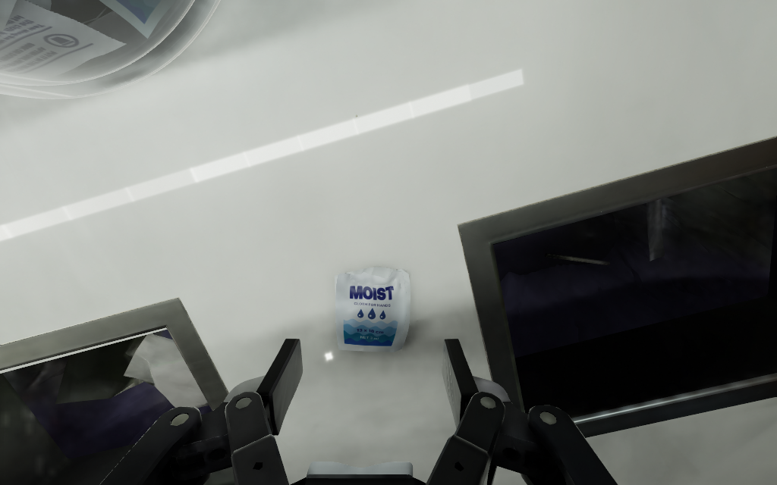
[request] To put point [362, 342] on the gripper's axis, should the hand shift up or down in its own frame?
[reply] down
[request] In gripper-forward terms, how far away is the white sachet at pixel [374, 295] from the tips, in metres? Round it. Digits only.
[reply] 0.03
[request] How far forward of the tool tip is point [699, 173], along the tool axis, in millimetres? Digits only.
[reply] 36
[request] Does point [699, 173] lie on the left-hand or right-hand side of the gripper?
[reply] right
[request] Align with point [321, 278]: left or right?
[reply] left
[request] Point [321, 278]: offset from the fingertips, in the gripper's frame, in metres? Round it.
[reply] 0.03 left, 0.02 up, 0.04 forward
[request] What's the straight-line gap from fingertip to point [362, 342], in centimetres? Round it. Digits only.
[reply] 4
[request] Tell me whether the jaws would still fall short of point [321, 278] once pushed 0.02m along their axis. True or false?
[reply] true
